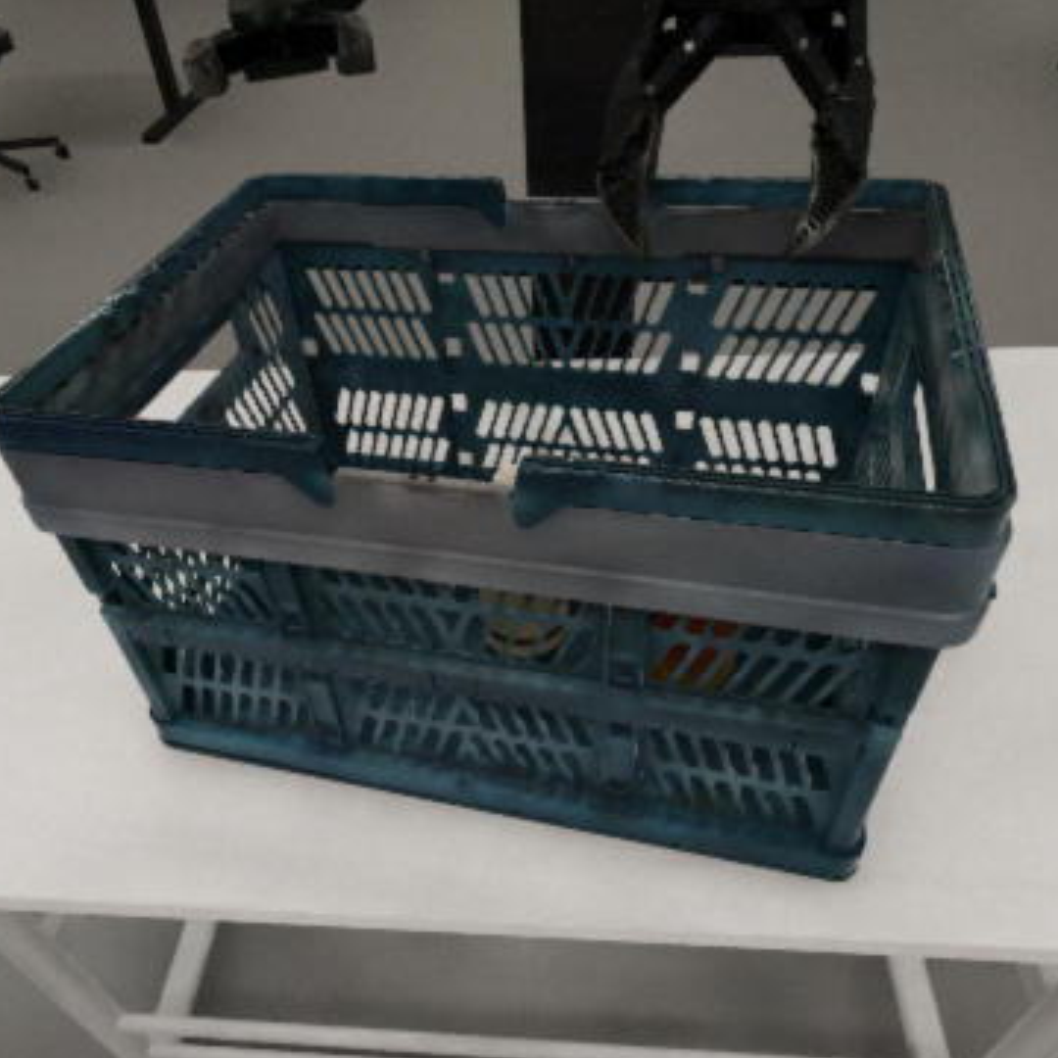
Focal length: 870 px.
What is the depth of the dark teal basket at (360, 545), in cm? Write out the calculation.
True size ≈ 42.3 cm
Opposite edges: (26, 510), (1013, 533)
Size in the image = √((1013 − 26)² + (533 − 510)²) = 987 px
Depth = focal length × true size / size in the image = 870 × 42.3 / 987 = 37.3 cm
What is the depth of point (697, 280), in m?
0.557
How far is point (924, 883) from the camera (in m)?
0.466
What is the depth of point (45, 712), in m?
0.603
